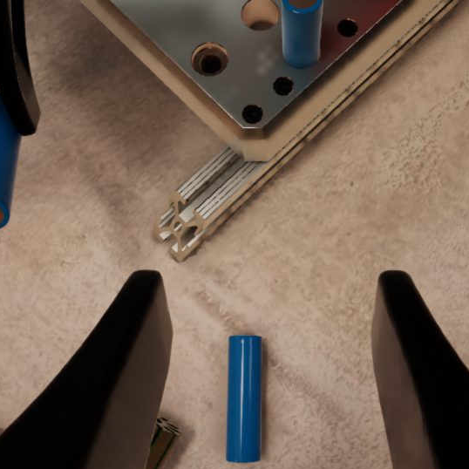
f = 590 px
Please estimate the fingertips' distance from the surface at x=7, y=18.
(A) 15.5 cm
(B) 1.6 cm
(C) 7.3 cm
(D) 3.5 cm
A
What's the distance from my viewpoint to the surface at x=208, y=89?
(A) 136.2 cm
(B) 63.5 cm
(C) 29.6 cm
C
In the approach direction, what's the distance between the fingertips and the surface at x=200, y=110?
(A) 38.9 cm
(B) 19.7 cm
B
